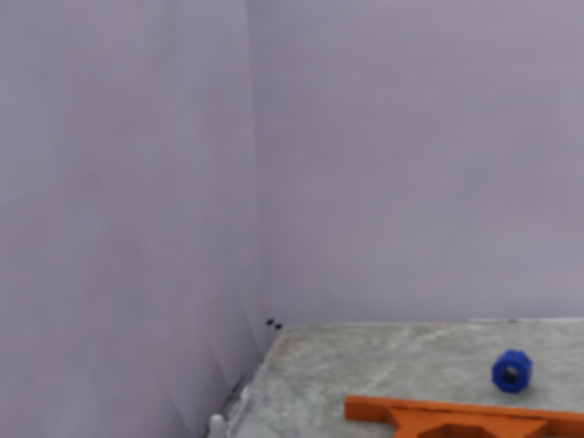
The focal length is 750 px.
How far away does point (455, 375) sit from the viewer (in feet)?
2.133

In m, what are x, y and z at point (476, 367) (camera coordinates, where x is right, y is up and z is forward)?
(0.166, -0.135, 0.661)

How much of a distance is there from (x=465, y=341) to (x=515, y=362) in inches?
4.97

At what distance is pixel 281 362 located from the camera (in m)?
0.706

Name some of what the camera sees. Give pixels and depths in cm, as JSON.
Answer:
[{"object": "blue nut", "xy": [520, 367], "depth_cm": 59.7}]

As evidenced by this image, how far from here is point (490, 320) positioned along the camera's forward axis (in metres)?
0.809

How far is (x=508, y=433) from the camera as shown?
516mm

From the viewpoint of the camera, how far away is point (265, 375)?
0.681 metres

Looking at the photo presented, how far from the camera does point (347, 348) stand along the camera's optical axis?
728 mm

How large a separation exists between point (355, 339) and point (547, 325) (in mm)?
200

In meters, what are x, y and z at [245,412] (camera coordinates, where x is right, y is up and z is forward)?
(-0.036, -0.156, 0.613)

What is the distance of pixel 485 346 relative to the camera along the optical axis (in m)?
0.707

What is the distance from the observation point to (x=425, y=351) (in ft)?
2.314

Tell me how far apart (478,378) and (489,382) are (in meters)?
0.011
